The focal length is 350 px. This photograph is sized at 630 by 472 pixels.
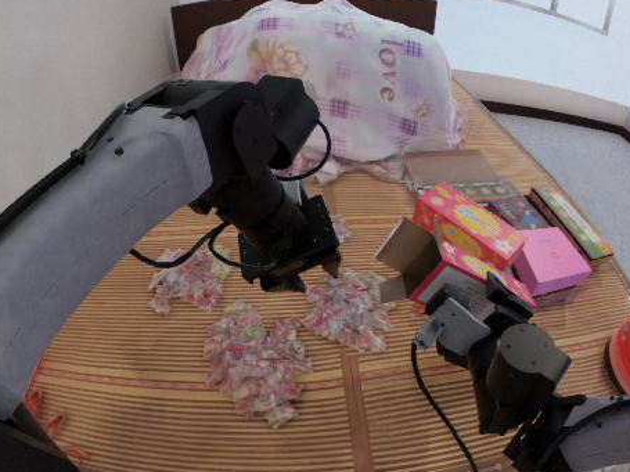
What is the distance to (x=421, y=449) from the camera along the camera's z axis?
1.348 feet

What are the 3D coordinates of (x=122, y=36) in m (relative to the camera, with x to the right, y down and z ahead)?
(-0.841, -0.883, 1.222)

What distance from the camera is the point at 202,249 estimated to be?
73.7 centimetres

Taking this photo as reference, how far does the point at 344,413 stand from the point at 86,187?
454 mm

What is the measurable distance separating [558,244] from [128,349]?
84.1 centimetres

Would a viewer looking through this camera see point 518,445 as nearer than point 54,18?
Yes

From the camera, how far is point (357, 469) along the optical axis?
399mm

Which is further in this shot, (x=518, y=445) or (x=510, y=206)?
(x=510, y=206)

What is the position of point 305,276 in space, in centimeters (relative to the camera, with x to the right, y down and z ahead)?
(-1.9, 7.7, 67.6)

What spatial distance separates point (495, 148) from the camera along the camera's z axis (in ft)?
3.59

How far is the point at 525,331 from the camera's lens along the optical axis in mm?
276

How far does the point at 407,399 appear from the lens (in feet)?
1.54

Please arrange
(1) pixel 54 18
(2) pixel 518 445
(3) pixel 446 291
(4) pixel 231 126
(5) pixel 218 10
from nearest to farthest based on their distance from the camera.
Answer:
(4) pixel 231 126 → (2) pixel 518 445 → (3) pixel 446 291 → (1) pixel 54 18 → (5) pixel 218 10

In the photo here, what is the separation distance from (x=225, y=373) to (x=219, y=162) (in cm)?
40.2

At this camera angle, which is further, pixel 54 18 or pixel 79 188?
pixel 54 18

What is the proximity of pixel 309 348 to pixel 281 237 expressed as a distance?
1.012 feet

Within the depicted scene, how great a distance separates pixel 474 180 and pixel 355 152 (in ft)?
1.10

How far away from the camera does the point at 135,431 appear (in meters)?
0.43

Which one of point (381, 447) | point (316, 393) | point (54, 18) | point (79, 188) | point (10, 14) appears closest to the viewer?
point (79, 188)

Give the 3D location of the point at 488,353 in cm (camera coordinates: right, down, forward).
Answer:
(19.2, 12.8, 34.3)

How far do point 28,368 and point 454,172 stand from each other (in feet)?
3.14

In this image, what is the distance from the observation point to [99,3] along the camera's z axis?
0.99 metres

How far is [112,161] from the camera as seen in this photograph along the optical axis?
0.496 ft
